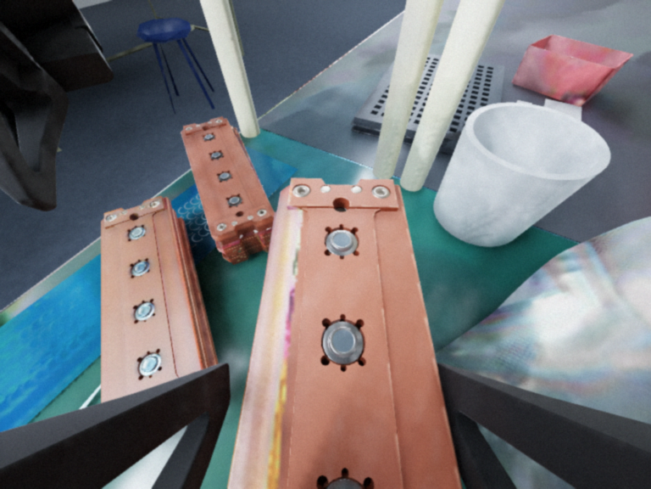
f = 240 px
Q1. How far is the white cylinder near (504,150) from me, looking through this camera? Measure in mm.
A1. It's roughly 271 millimeters from the lens.

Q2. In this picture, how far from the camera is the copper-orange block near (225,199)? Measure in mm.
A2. Looks like 243 millimeters.

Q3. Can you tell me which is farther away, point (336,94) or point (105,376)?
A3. Point (336,94) is farther.

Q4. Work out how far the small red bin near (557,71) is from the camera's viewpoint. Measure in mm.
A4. 414 millimeters, roughly.

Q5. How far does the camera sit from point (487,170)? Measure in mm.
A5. Its depth is about 200 millimeters.

